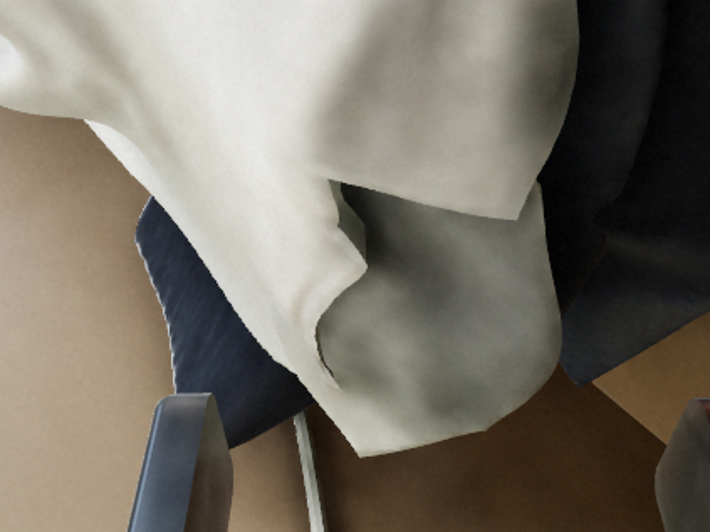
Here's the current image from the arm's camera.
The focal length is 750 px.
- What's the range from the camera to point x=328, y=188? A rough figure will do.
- Roughly 13 centimeters.
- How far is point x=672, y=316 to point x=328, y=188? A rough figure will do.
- Roughly 9 centimeters.
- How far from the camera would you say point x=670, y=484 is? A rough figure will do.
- Roughly 10 centimeters.
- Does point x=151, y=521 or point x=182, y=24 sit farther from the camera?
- Point x=182, y=24.
